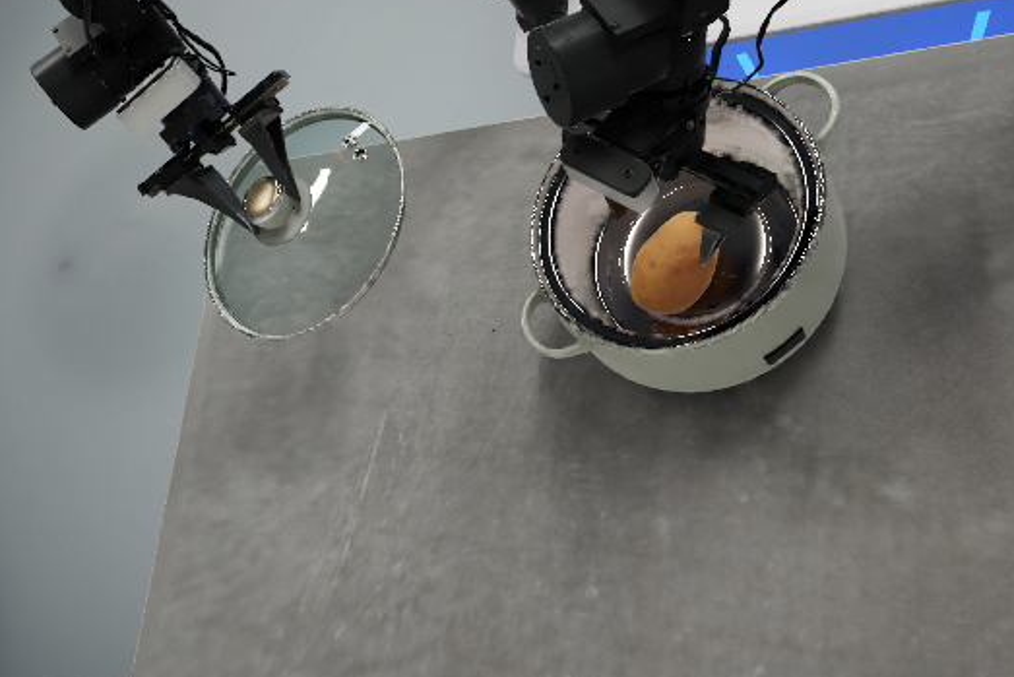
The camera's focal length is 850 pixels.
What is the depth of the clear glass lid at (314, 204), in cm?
79.2
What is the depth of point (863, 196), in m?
0.749
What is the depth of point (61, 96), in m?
0.692
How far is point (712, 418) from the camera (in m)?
0.759
